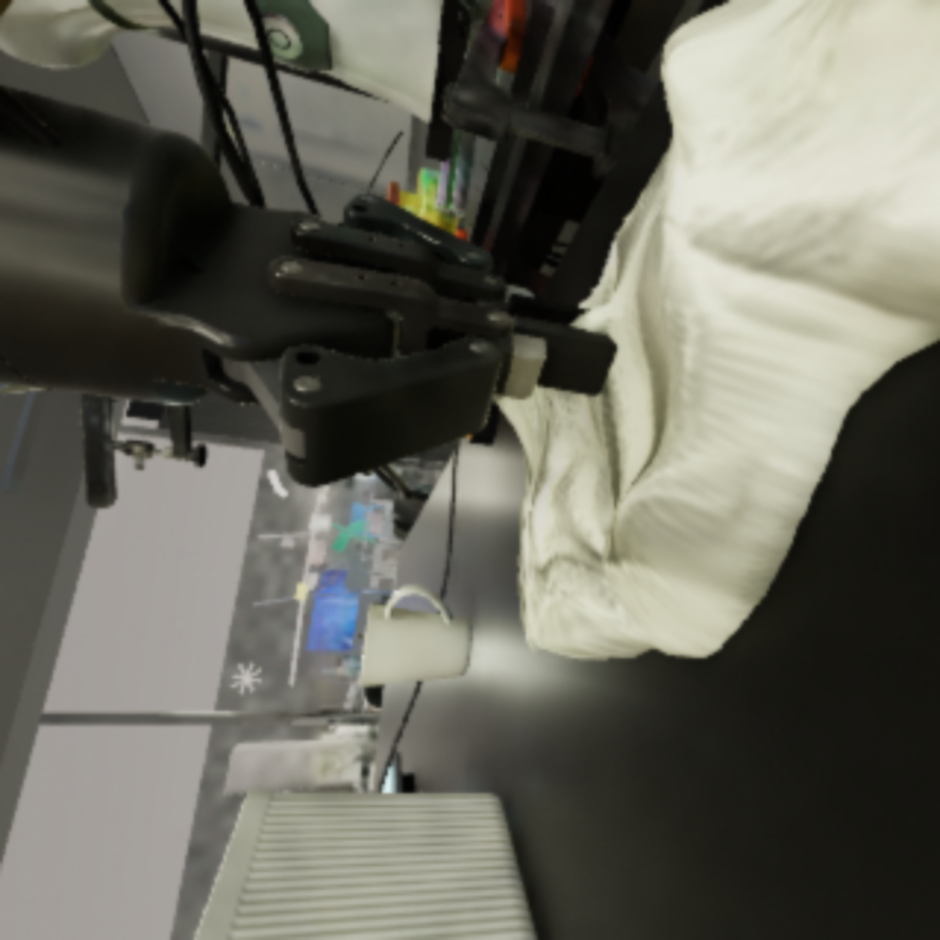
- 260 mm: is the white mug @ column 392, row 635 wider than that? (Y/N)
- N
